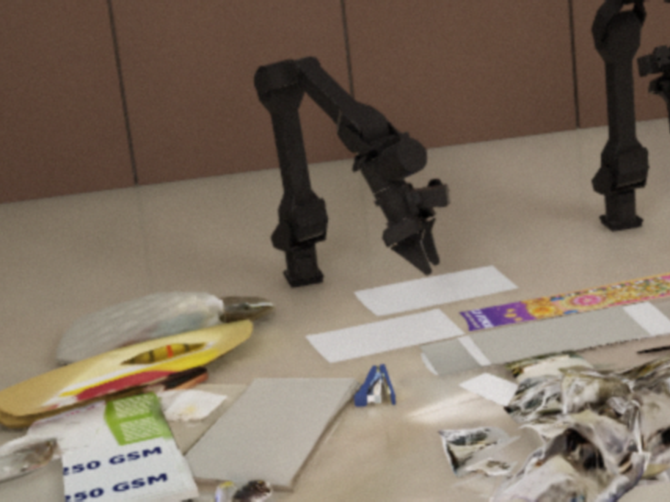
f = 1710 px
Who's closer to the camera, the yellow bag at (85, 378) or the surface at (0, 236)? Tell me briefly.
The yellow bag at (85, 378) is the nearer one.
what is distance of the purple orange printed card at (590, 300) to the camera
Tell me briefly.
Looks like 2.85 meters.
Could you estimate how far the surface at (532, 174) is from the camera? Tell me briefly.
Approximately 3.57 meters.
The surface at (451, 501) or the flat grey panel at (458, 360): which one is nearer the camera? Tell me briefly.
The surface at (451, 501) is in front.
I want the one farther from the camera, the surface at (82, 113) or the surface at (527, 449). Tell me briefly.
The surface at (82, 113) is further.
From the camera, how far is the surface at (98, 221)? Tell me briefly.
Roughly 3.58 meters from the viewpoint.
